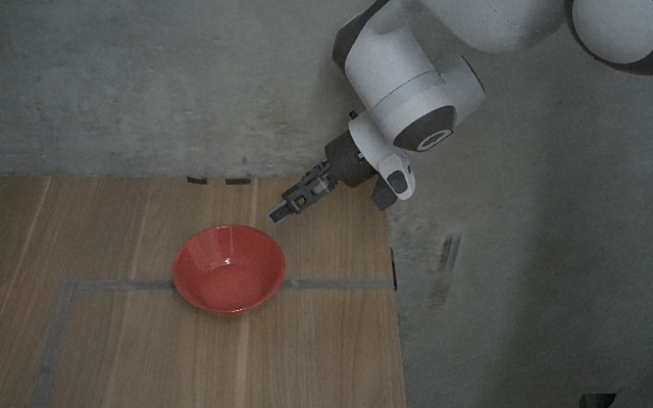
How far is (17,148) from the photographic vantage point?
47.84 inches

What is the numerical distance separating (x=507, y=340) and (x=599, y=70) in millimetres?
719

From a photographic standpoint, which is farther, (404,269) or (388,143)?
(404,269)

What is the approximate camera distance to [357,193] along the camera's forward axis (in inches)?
49.02

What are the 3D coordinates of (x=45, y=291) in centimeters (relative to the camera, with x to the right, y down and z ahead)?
(-41.1, 12.8, 108.4)

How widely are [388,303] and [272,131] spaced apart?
333mm

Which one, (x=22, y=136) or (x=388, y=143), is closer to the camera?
(x=388, y=143)

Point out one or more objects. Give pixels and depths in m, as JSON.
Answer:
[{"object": "red bowl", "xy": [231, 260], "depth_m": 1.130}]

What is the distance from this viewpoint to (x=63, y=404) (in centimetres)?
96.2

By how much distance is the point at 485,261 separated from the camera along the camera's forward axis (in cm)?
143.0

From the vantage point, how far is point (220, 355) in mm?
1021

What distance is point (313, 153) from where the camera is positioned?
1226 mm

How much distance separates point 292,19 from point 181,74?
0.194 m

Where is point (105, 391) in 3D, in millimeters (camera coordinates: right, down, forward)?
(-291, 247, 977)

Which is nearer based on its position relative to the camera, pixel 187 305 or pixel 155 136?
pixel 187 305

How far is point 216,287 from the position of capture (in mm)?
1098

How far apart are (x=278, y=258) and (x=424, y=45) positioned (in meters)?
0.376

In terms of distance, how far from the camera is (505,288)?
58.71 inches
